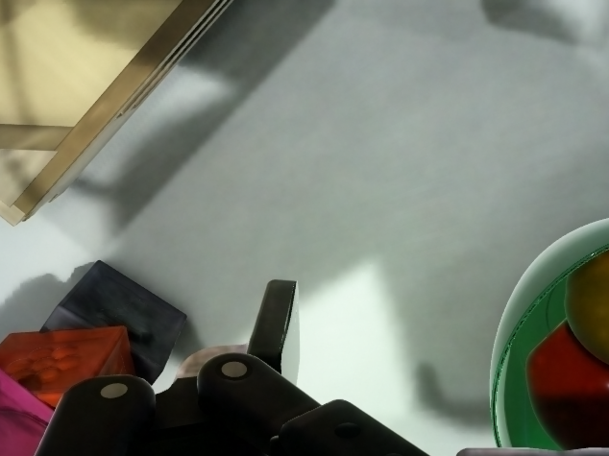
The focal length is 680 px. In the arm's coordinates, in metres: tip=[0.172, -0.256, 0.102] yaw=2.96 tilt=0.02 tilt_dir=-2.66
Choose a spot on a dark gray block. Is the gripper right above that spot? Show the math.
Dark gray block: pixel (97, 308)
Where the gripper would land: (413, 145)
Error right in the picture ~ -0.147 m
Error up in the picture ~ -0.069 m
Picture right, in the arm's axes = (cos(yaw), sin(yaw)) = (cos(2.96), sin(2.96)) = (-0.984, 0.181)
Picture up, in the arm's axes = (-sin(yaw), cos(yaw)) = (-0.181, -0.984)
Move = error right * picture right + error up * picture up = -0.147 * (-0.984, 0.181) + (-0.069) * (-0.181, -0.984) = (0.157, 0.041) m
Goal = tip + move = (0.172, -0.256) + (0.157, 0.041) = (0.329, -0.215) m
Length of the move = sqrt(0.157**2 + 0.041**2) = 0.162 m
Lined up (within 0.02 m)? 0.162 >= 0.02, so no
